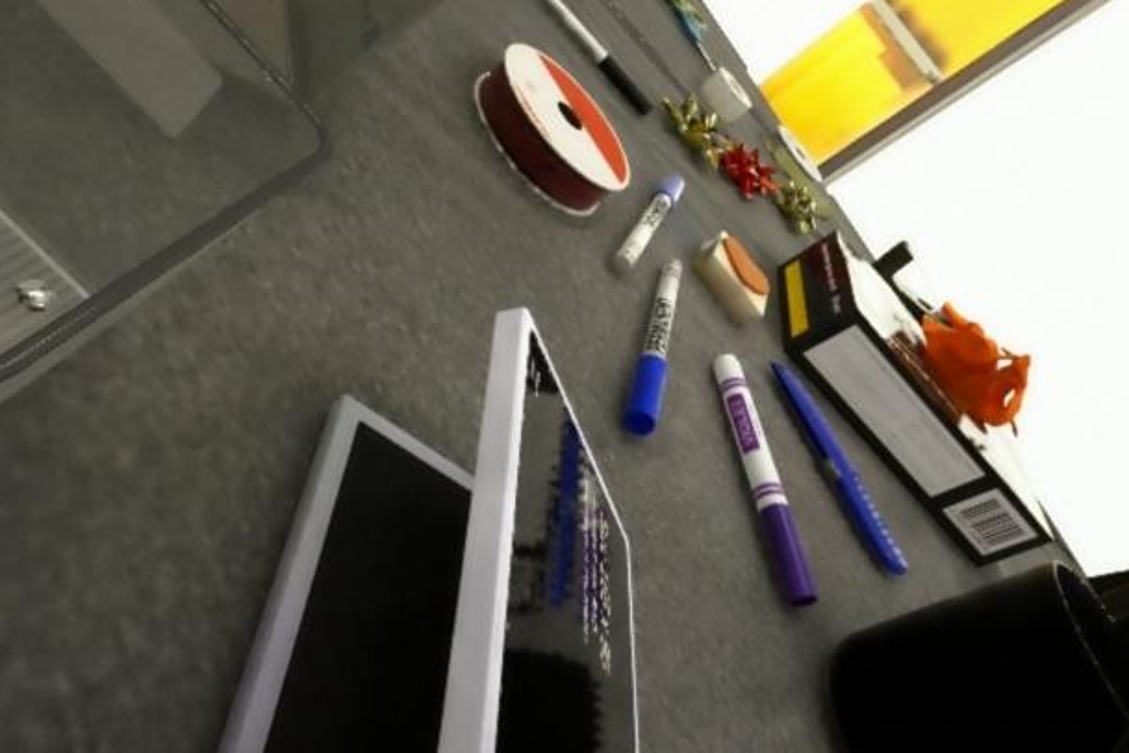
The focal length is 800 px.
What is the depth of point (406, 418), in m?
0.259
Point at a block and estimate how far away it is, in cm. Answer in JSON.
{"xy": [722, 277], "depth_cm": 51.5}
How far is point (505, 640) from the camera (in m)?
0.141
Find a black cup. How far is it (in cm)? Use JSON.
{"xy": [937, 709], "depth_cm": 30.5}
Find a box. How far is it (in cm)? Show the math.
Location: (857, 351)
Edge pixels: (867, 446), (941, 381)
Size in pixels = sqrt((941 - 867)^2 + (446 - 381)^2) = 98 px
Real size: about 7.1 cm
Depth = focal length * real size / size in pixels = 800 * 7.1 / 98 = 58.0 cm
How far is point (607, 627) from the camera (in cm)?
21.2
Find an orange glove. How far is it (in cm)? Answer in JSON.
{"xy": [979, 355], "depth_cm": 54.9}
